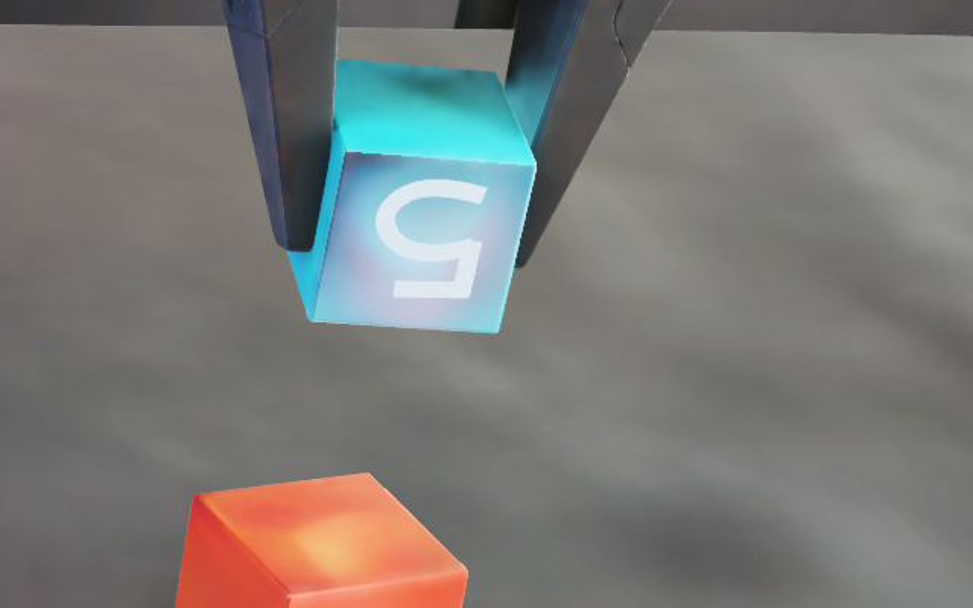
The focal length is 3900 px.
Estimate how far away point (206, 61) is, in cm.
79.0
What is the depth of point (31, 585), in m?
0.592
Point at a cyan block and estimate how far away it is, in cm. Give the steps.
Position in the image: (446, 157)
Opposite edges: (385, 326), (445, 68)
Size in the image = sqrt((445 - 385)^2 + (326 - 68)^2) = 265 px
Real size: about 4.2 cm
Depth = focal length * real size / size in the image = 3900 * 4.2 / 265 = 61.8 cm
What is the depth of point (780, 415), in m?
0.689
